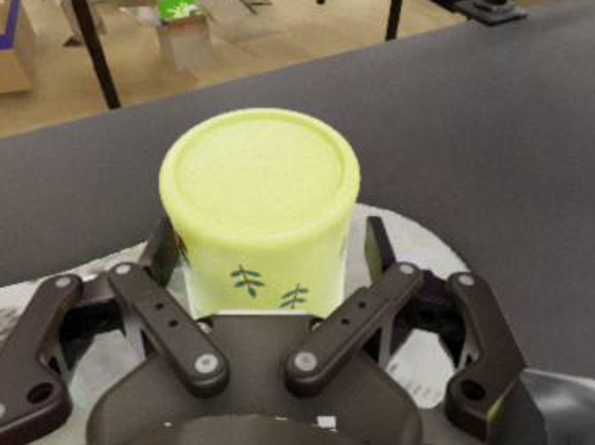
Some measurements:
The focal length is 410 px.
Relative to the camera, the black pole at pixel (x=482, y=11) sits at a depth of 53.0 centimetres.
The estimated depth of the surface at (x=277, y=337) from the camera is 12.8 centimetres.
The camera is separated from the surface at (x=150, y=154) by 34.4 centimetres.
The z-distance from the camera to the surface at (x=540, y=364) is 24.1 centimetres.
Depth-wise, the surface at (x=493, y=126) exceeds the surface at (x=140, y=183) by 5.8 centimetres.
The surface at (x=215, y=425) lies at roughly 7.6 centimetres from the camera.
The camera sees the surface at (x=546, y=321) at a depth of 25.7 centimetres.
